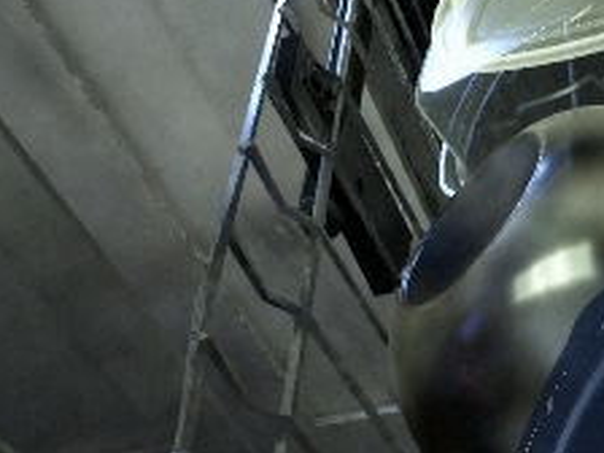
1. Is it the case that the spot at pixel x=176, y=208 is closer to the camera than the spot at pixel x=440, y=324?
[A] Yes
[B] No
[B] No
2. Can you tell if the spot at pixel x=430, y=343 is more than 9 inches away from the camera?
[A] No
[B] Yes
[B] Yes
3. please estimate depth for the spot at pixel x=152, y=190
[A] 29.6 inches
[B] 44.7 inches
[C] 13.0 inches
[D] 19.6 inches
[A] 29.6 inches
